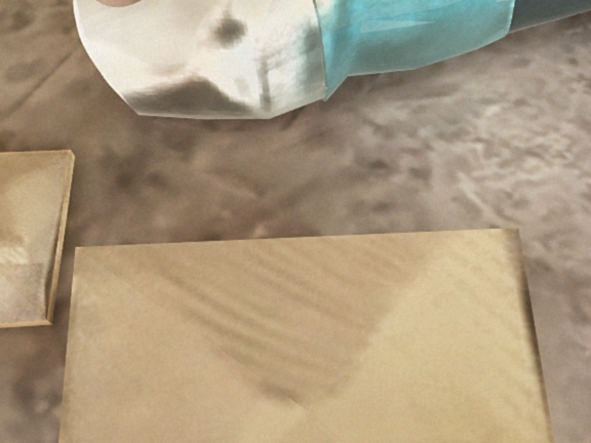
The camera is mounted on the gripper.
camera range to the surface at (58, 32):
28.3 centimeters.
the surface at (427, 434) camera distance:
9.1 centimeters.
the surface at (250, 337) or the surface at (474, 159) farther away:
The surface at (474, 159).
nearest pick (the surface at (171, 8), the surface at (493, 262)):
The surface at (493, 262).
